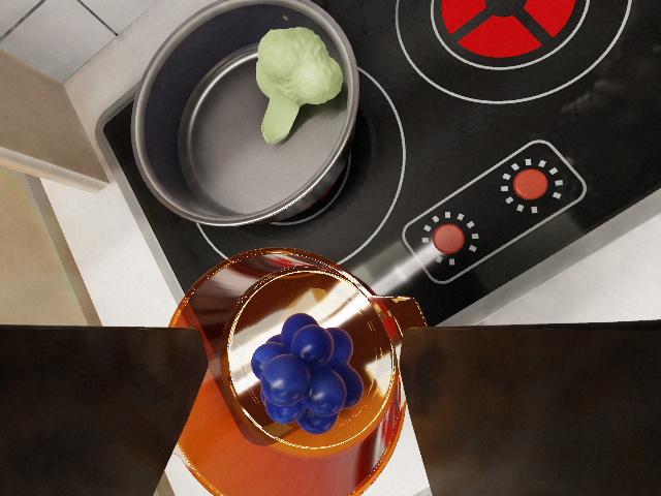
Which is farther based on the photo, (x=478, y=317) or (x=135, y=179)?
(x=135, y=179)

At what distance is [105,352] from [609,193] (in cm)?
16.1

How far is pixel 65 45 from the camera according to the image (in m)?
0.192

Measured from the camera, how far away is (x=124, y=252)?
0.604ft

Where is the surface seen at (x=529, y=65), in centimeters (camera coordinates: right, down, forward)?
(8.0, -7.4, 14.2)

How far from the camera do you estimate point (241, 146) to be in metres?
0.169

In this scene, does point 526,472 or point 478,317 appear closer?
point 526,472

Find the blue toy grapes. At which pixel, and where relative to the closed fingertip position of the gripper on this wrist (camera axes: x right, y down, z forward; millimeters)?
[316, 360], offset (2, 17, 43)

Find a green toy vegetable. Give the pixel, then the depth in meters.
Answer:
(286, 71), 0.136 meters

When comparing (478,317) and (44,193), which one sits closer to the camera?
(478,317)

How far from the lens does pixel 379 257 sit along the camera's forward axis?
0.485 feet

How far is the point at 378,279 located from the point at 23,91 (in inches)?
7.70

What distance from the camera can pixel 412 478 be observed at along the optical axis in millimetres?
139

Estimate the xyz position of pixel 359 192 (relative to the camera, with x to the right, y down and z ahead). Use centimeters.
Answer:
(1.3, -2.4, 15.3)

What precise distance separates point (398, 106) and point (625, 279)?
0.110 meters

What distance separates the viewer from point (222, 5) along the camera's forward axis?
14.7cm

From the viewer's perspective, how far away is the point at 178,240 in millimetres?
172

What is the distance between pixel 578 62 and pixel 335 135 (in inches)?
3.93

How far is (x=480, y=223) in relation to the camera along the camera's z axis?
5.50 inches
